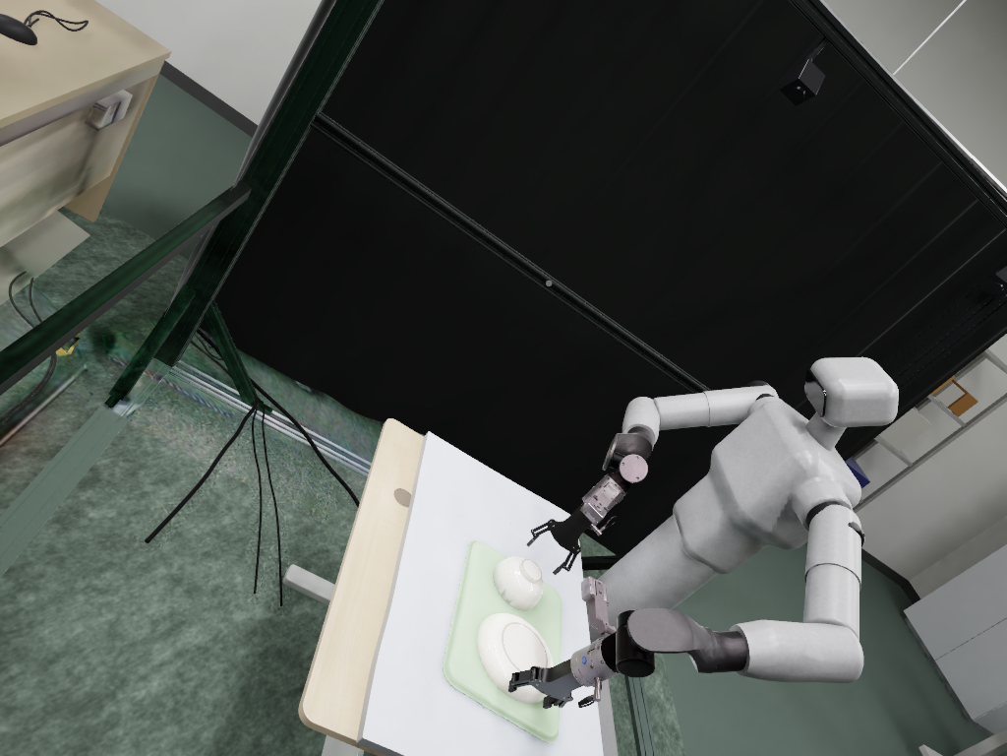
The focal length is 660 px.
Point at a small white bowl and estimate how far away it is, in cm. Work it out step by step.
Pixel: (520, 573)
Edges: (500, 562), (538, 600)
Apparent span = sqrt((538 - 500)**2 + (600 - 562)**2) = 54 px
Real span ~ 11.1 cm
Distance = focal length * real span / apparent span = 660 * 11.1 / 54 = 135.7 cm
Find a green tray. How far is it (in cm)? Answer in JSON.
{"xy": [476, 591], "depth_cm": 133.2}
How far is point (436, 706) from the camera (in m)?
1.096
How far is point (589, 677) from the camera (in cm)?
104.1
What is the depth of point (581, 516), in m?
1.370
